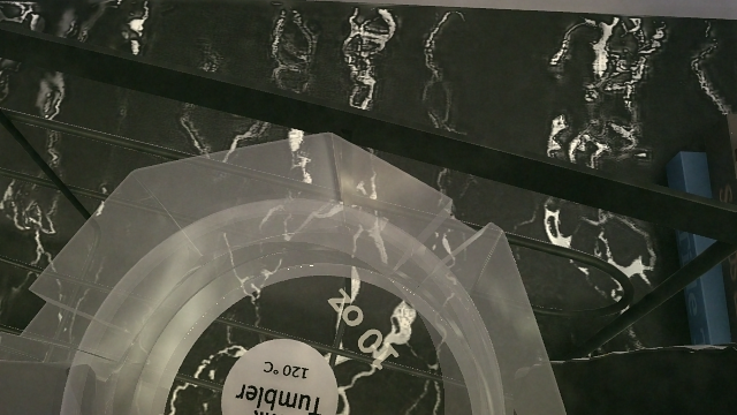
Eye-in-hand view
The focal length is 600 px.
the black wire dish rack at (579, 183) L/R of the fingertips:
right
EE-frame vertical error the black wire dish rack at (579, 183):
up: 1 cm
the black wire dish rack at (579, 183) forward separation from the gripper tips along the approach axis:
5 cm
